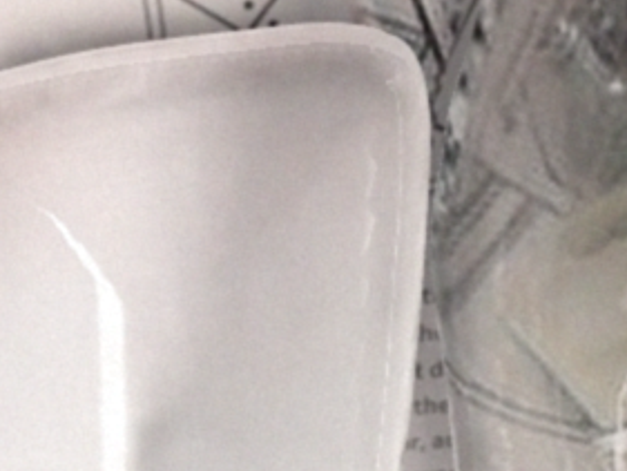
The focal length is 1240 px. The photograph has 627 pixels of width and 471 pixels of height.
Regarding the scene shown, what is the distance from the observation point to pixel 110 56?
5.44 inches

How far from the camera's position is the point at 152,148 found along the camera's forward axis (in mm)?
137

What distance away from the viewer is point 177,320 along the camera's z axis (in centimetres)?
13.9

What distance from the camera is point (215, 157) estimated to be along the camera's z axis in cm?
13.7

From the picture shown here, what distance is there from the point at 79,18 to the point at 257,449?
0.056 m

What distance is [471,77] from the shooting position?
0.483ft

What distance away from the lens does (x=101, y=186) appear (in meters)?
0.136

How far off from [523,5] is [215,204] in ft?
0.138

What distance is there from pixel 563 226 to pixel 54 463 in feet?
0.220

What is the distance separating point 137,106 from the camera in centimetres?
13.6

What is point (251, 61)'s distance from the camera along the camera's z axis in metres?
0.137

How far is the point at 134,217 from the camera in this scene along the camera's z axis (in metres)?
0.137

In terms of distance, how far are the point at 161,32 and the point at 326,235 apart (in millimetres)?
32

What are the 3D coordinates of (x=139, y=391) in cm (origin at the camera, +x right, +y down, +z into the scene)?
(-2.0, 1.8, 14.2)

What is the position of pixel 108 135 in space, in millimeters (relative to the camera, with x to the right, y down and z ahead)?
(-23, -11, 136)

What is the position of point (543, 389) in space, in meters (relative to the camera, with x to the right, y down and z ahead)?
(0.029, 0.019, 0.157)
